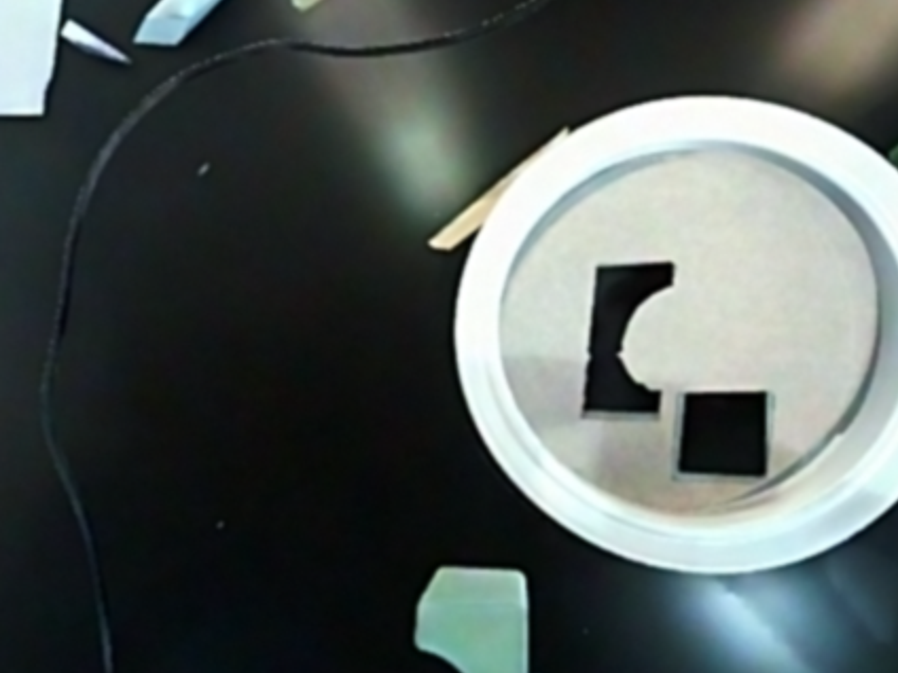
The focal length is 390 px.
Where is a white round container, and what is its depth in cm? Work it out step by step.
Location: (663, 356)
Endpoints: (633, 560), (785, 108)
Span in the image = √((785 - 633)² + (560 - 108)²) = 477 px
Actual span ≈ 17.7 cm
Depth = focal length × actual span / span in the image = 390 × 17.7 / 477 = 14.5 cm
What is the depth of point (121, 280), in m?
0.219
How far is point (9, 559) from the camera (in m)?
0.215
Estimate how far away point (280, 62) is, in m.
0.216
